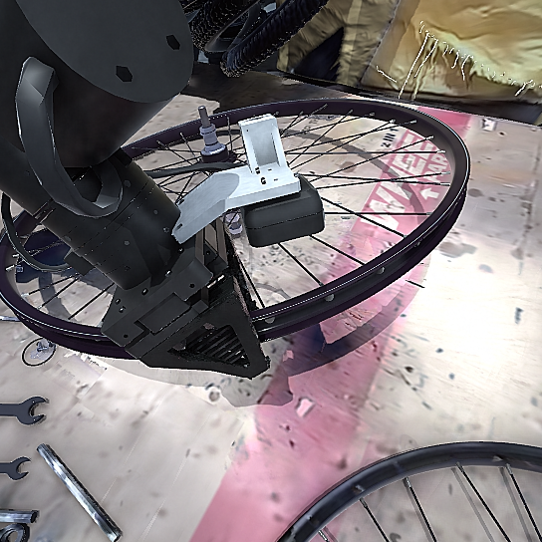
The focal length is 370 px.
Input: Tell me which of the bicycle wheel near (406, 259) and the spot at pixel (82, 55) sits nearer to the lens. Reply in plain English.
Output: the spot at pixel (82, 55)
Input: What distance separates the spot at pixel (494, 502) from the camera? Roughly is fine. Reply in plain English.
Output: Roughly 0.33 metres from the viewpoint.
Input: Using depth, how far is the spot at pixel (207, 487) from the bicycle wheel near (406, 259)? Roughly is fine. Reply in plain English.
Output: Around 0.27 metres.
